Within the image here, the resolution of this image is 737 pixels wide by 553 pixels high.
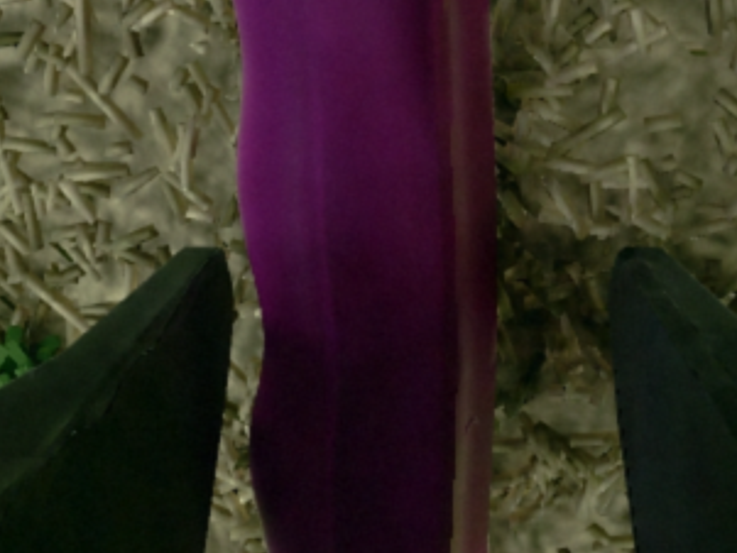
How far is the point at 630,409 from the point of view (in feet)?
0.458

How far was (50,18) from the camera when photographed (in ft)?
0.516

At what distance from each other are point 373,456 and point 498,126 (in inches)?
1.62

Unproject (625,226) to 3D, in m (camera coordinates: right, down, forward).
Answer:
(0.030, -0.006, 0.152)

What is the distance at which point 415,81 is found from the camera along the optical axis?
0.119 metres

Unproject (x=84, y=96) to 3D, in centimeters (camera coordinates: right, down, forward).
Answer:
(-3.5, -2.2, 16.1)

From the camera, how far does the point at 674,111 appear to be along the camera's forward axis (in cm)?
14.3

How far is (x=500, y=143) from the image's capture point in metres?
0.150

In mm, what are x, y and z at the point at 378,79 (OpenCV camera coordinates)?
(1, -18, 119)

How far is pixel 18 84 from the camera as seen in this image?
0.163 metres

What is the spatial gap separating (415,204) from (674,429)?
0.105ft

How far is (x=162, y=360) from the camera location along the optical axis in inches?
4.85

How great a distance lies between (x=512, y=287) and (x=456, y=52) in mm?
44

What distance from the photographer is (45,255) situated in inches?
6.87

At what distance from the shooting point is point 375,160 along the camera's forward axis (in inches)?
4.80

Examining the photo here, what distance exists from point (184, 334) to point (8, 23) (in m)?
0.052
